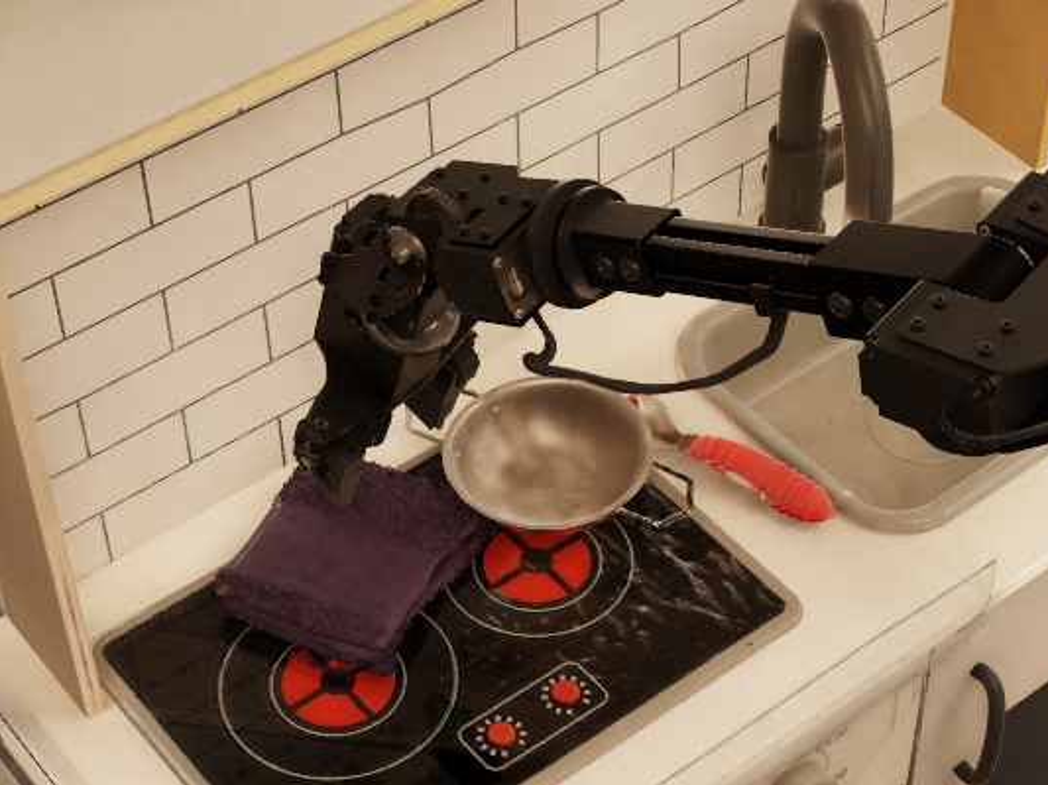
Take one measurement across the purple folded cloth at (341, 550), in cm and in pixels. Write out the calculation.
True size ≈ 8.9 cm
Opposite edges: (273, 503), (422, 607)
Size in the image = sqrt((422 - 273)^2 + (607 - 503)^2) = 182 px
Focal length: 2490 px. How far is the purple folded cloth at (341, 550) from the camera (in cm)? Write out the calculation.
Distance = focal length * true size / size in the image = 2490 * 8.9 / 182 = 121.8 cm
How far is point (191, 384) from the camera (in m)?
1.146
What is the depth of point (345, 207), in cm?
114.5
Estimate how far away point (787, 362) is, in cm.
135.6
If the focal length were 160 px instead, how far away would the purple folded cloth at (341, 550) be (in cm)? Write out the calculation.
Distance = focal length * true size / size in the image = 160 * 8.9 / 182 = 7.8 cm
